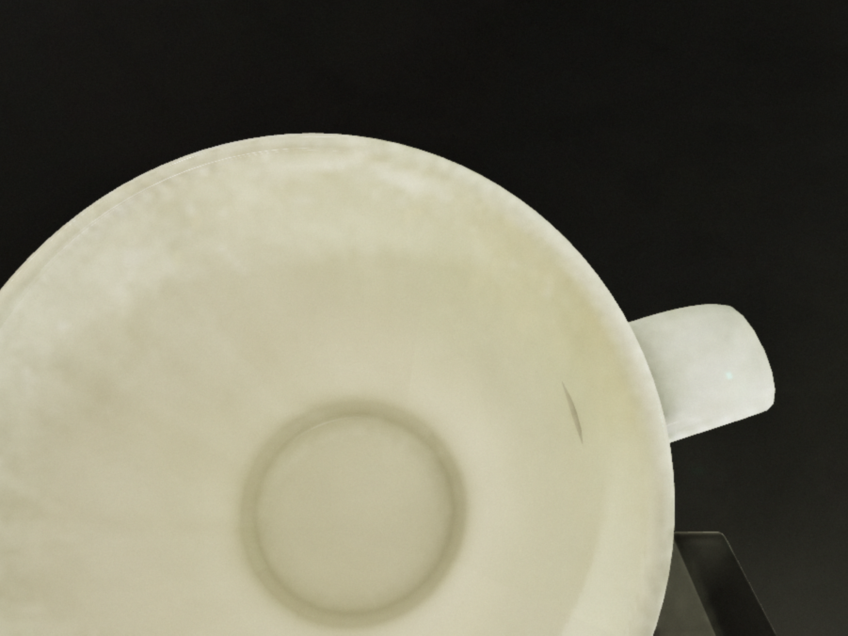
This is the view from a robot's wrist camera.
Operator: what sideways move puts the gripper in line with the surface at 151,416 (inches)? Digits only. Positive means right.
Robot: -1.5
Operator: do i go right to grab the surface at 328,410?
Robot: no
Operator: Determine the displacement, expressed in the gripper frame, that brings the fingertips to the surface at 505,58. I need it in inches. Digits only. Positive means right and down and forward.
Robot: (1.4, -1.9, 5.4)
Operator: Determine the axial distance between the fingertips and the surface at 328,410. I need it in inches. Digits only.
Robot: 2.5
Operator: how far do I still have to push forward to be even with the surface at 151,416
I need it in inches. Digits only.
Robot: 0.7
